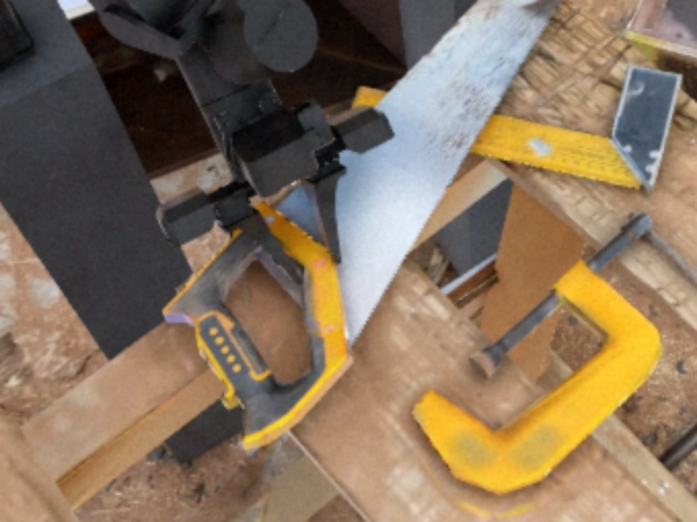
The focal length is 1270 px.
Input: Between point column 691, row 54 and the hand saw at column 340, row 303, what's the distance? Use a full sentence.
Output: The hand saw at column 340, row 303 lies at a distance from point column 691, row 54 of about 0.712 m.
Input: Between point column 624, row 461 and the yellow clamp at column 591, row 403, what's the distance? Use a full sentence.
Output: The yellow clamp at column 591, row 403 lies at a distance from point column 624, row 461 of about 0.827 m.
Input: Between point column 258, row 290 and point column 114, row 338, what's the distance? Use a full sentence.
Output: Point column 114, row 338 lies at a distance from point column 258, row 290 of about 0.573 m.
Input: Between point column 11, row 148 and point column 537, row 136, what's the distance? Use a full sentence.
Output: Point column 537, row 136 lies at a distance from point column 11, row 148 of about 0.495 m.
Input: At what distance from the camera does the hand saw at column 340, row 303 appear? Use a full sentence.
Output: The hand saw at column 340, row 303 is at a depth of 0.968 m.
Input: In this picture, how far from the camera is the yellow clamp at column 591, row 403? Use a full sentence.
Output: The estimated depth of the yellow clamp at column 591, row 403 from the camera is 0.928 m.
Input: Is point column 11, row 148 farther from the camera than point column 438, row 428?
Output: Yes
